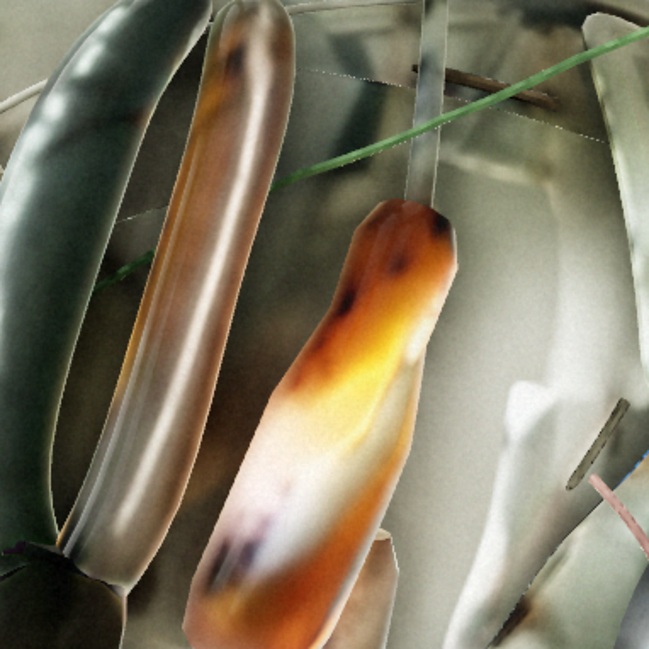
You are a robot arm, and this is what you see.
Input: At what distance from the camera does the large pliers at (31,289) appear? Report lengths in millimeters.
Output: 91 millimetres
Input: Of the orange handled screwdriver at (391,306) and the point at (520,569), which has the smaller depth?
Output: the orange handled screwdriver at (391,306)
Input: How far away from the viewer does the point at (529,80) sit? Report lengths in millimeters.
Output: 112 millimetres
